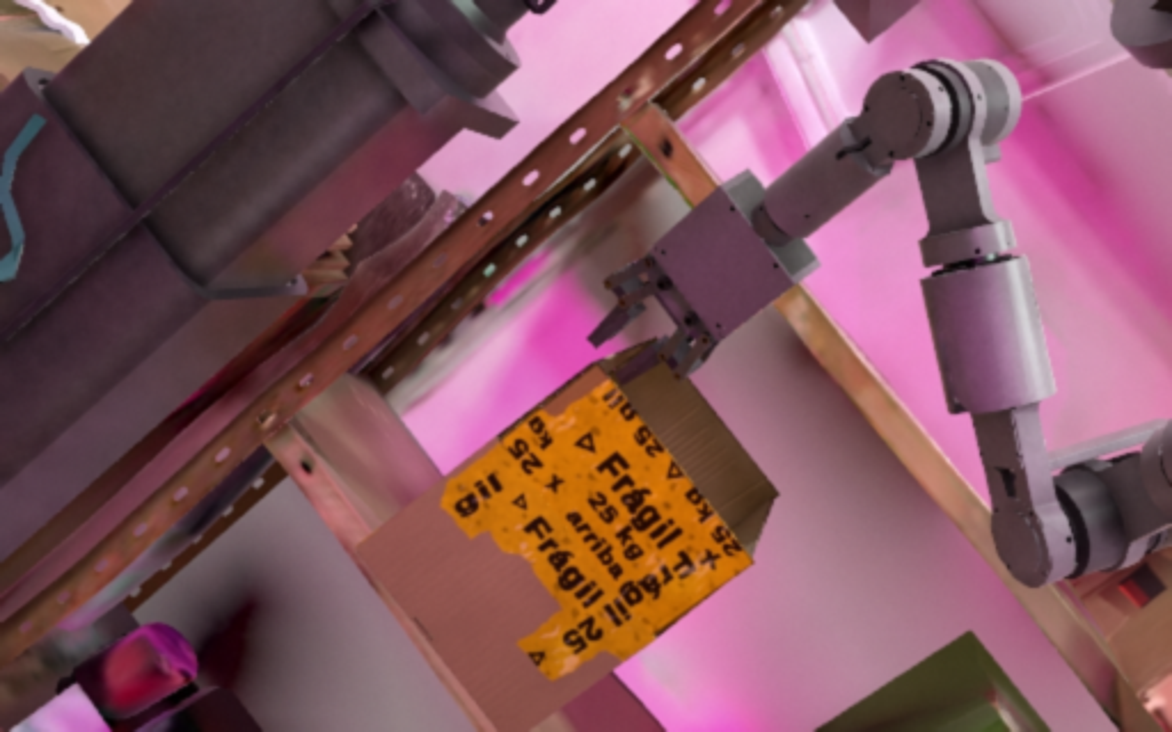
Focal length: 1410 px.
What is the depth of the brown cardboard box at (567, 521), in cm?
114.8
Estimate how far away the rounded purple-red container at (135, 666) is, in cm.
150.8
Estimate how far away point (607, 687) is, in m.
1.511
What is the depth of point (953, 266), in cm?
93.7
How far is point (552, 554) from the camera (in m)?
1.154
